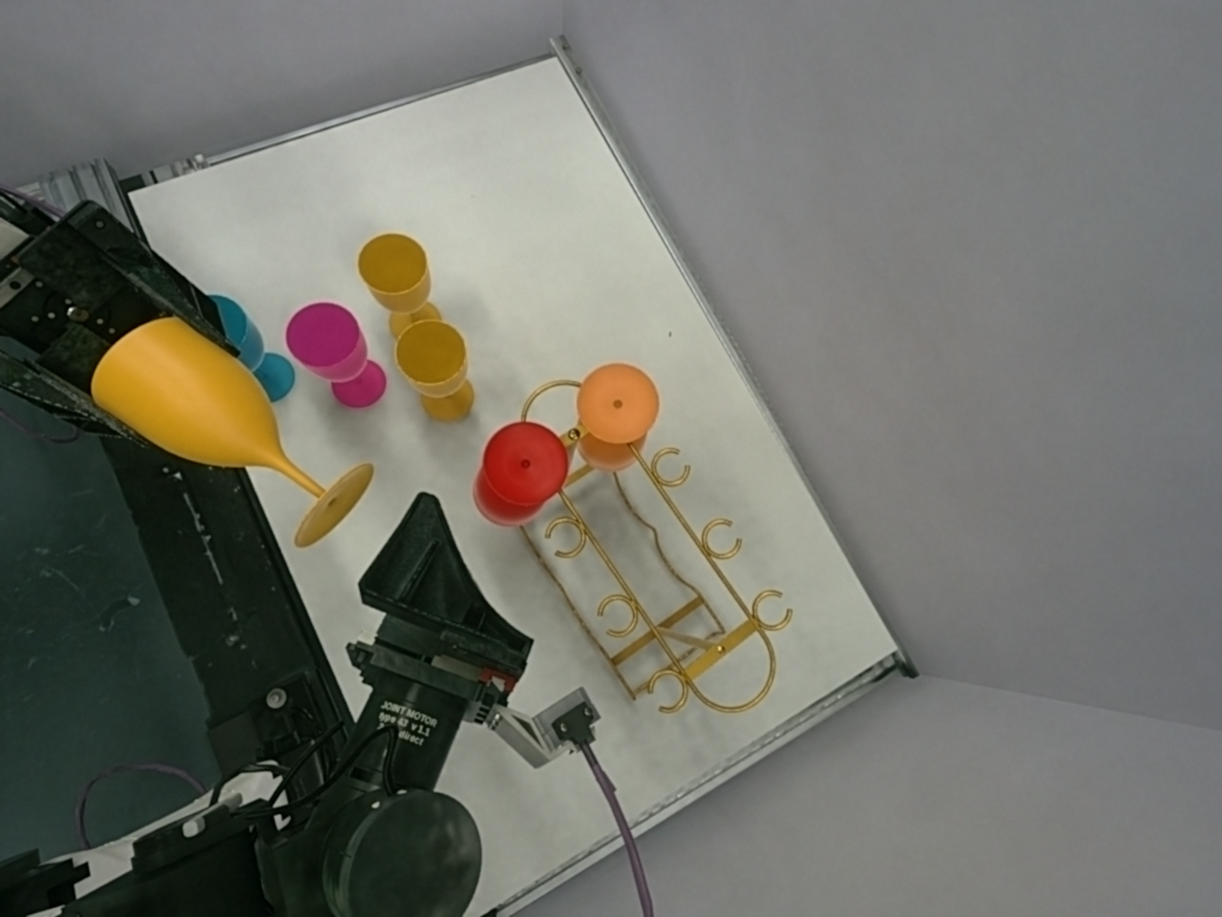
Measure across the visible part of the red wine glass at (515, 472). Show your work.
Real span ~ 7.1 cm
Edges: (483, 456), (556, 493)
Apparent span = sqrt((556 - 483)**2 + (493 - 456)**2) = 82 px
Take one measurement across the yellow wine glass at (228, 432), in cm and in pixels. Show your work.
Real span ~ 6.4 cm
Edges: (206, 464), (261, 386)
Apparent span = sqrt((261 - 206)**2 + (464 - 386)**2) = 95 px
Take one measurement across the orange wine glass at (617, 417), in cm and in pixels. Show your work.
Real span ~ 7.1 cm
Edges: (578, 417), (656, 417)
Apparent span = 656 - 578 = 78 px
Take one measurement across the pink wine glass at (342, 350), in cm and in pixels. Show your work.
Real span ~ 7.8 cm
Edges: (317, 376), (361, 331)
Apparent span = sqrt((361 - 317)**2 + (376 - 331)**2) = 63 px
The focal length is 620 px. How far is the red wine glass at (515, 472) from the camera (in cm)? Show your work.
Distance = focal length * real span / apparent span = 620 * 7.1 / 82 = 53.7 cm
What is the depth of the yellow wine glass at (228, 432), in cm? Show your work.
Distance = focal length * real span / apparent span = 620 * 6.4 / 95 = 41.8 cm
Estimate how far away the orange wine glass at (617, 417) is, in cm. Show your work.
Distance = focal length * real span / apparent span = 620 * 7.1 / 78 = 56.4 cm
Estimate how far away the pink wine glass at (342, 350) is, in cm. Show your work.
Distance = focal length * real span / apparent span = 620 * 7.8 / 63 = 76.8 cm
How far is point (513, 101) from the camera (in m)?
1.02
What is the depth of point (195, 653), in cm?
78.2
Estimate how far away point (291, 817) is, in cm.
60.8
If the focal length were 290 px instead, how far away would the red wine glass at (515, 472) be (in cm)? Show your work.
Distance = focal length * real span / apparent span = 290 * 7.1 / 82 = 25.1 cm
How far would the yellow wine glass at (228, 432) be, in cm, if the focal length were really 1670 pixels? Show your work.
Distance = focal length * real span / apparent span = 1670 * 6.4 / 95 = 112.5 cm
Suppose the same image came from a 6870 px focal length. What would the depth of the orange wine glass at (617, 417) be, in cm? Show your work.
Distance = focal length * real span / apparent span = 6870 * 7.1 / 78 = 625.3 cm
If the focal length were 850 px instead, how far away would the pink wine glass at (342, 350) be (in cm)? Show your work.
Distance = focal length * real span / apparent span = 850 * 7.8 / 63 = 105.2 cm
